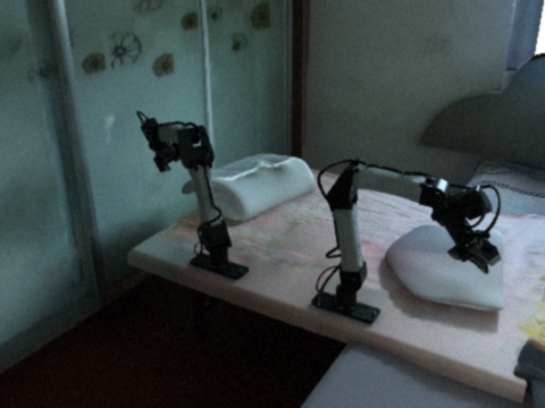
Question: What's the distance to the point at x=365, y=203 from the camera position in m? Round it. Number only.
Answer: 2.5

Question: Compute the depth of the point at x=23, y=163 in camera coordinates. Report lengths in m. Round it. Number only.
Answer: 2.1

Question: Which is more close to camera, the point at x=489, y=379 or the point at x=387, y=255?
Answer: point at x=489, y=379

